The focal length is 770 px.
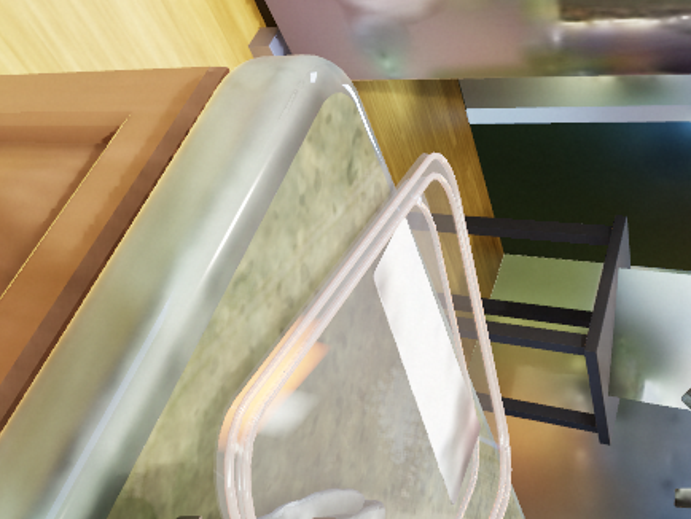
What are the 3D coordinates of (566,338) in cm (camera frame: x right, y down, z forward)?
(53.2, 19.1, 189.5)

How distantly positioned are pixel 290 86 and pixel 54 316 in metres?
0.098

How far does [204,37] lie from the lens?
5.249 ft

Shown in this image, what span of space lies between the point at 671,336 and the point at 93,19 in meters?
1.527

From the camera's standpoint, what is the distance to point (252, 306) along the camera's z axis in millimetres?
210

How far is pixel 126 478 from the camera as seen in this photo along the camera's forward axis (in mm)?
171

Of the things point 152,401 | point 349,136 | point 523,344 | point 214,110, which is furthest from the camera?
point 523,344

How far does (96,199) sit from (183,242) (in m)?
0.072

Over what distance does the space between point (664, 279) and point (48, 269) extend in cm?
192.5

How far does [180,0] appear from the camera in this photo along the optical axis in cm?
152.3

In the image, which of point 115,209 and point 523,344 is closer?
point 115,209

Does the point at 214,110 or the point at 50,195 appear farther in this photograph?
the point at 50,195

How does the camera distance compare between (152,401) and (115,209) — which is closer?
(152,401)

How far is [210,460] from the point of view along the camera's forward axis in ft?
0.656

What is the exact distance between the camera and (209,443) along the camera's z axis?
0.198 metres

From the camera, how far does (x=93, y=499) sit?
164 millimetres

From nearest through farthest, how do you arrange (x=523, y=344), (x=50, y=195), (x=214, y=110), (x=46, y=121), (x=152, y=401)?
(x=152, y=401) < (x=214, y=110) < (x=50, y=195) < (x=46, y=121) < (x=523, y=344)

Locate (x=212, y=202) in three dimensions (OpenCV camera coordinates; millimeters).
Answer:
(-35, -15, 204)

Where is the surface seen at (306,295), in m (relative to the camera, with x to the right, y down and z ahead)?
(-0.012, 0.011, 0.236)

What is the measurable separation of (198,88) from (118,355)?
0.420ft

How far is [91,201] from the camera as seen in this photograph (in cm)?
25.4

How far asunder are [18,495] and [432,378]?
0.525 feet

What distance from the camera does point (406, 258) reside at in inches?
10.97
